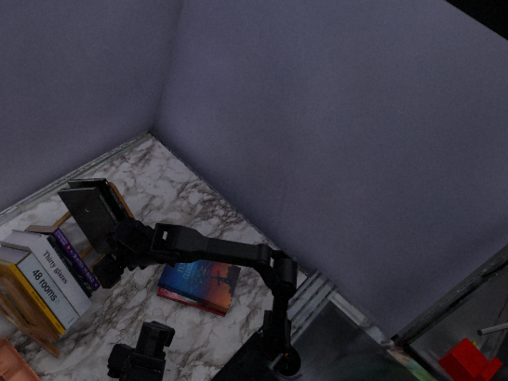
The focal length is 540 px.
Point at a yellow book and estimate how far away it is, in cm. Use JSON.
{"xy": [9, 269], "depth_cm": 116.1}
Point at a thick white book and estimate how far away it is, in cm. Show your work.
Pixel: (57, 301)
Edges: (0, 244), (77, 319)
Size in pixels = sqrt((77 - 0)**2 + (319 - 244)**2) = 107 px
True size ~ 25.4 cm
Depth = focal length * true size / size in pixels = 540 * 25.4 / 107 = 128.2 cm
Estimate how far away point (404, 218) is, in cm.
139.8
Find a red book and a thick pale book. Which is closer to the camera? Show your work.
Red book: at (173, 297), depth ~ 149.8 cm
Thick pale book: at (44, 256), depth ~ 120.9 cm
Compare the depths: 120.9 < 149.8
Closer to the camera: thick pale book
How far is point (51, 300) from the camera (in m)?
1.223
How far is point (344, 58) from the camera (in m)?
1.284
